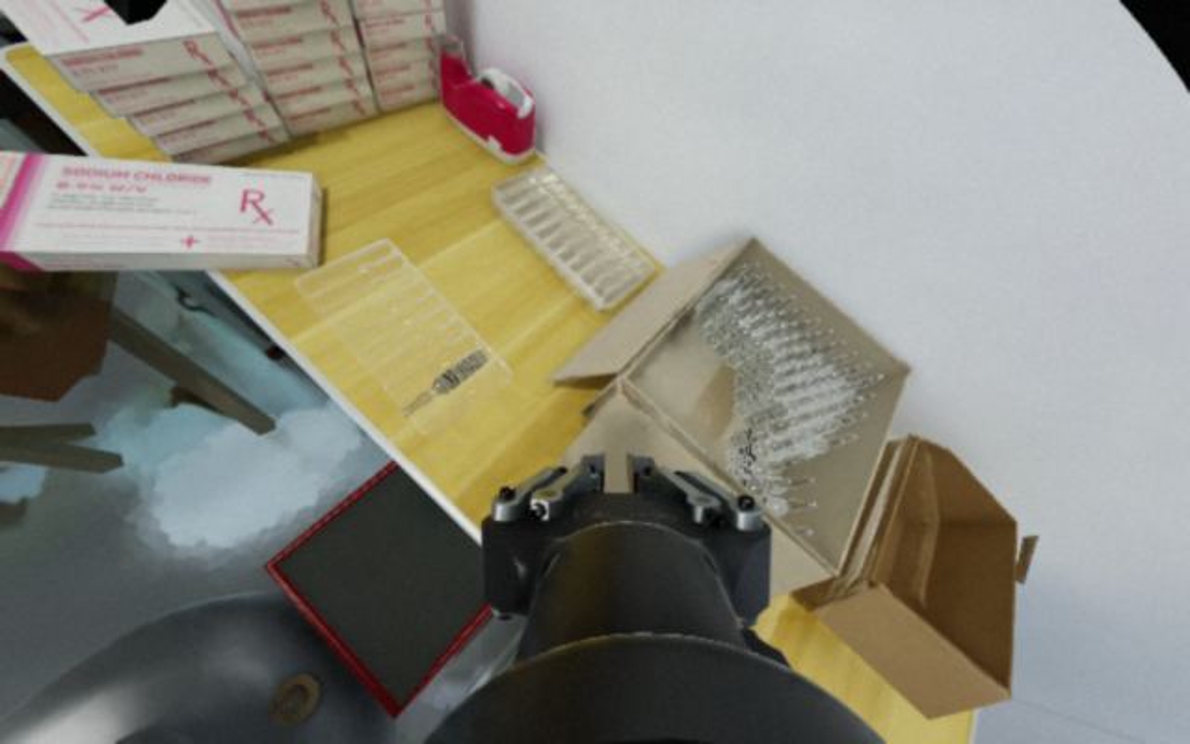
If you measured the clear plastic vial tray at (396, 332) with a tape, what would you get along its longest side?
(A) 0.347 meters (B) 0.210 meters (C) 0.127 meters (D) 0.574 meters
B
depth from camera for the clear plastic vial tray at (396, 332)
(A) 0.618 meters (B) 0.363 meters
B
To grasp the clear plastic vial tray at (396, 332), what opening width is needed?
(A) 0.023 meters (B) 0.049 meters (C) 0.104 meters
C
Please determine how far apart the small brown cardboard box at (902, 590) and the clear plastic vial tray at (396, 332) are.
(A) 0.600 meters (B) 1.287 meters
A
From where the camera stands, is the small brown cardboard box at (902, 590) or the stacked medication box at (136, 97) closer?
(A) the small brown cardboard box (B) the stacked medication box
B
